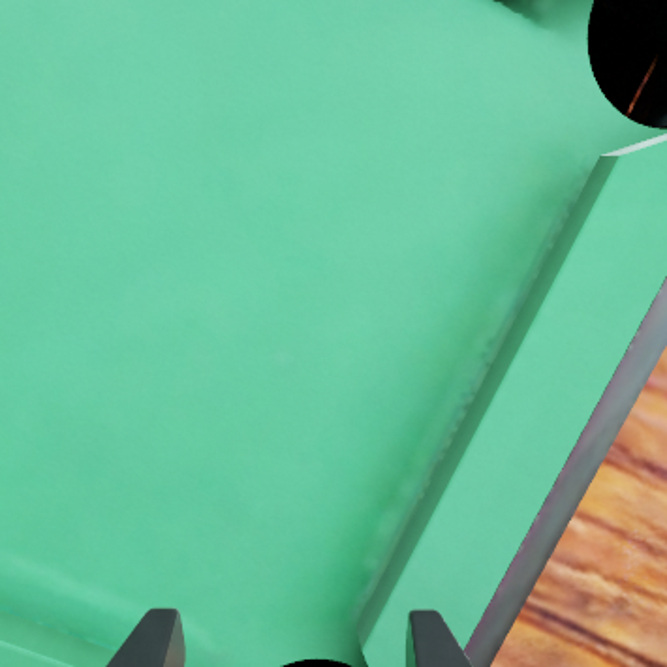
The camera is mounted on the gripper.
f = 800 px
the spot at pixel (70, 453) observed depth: 6.8 inches
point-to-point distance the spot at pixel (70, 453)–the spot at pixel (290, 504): 1.9 inches
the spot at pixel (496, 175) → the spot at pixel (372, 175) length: 1.1 inches
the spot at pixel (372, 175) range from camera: 6.7 inches
